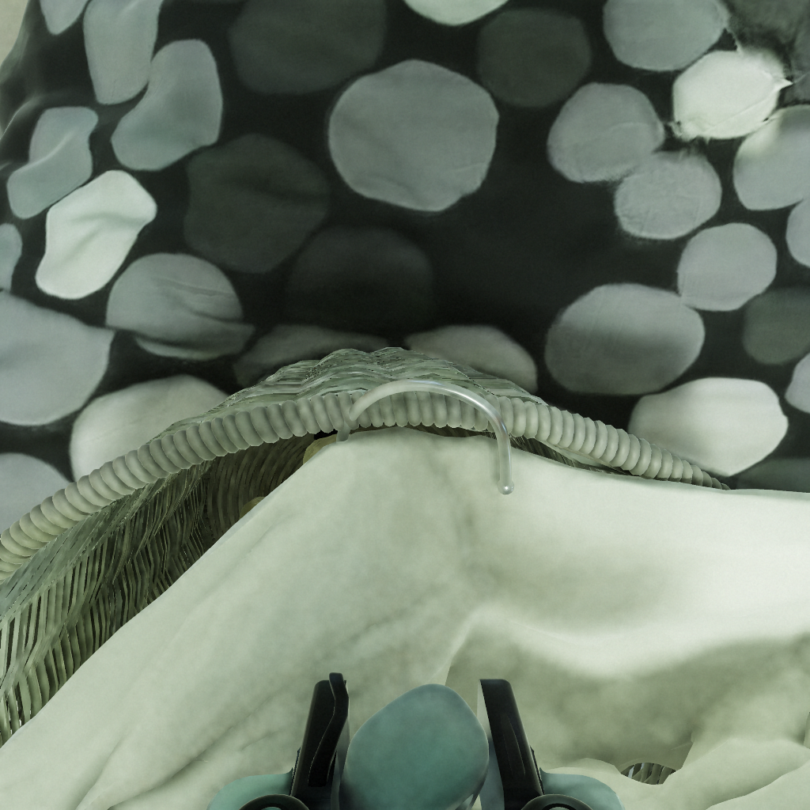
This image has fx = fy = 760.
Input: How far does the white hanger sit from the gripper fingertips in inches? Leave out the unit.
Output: 3
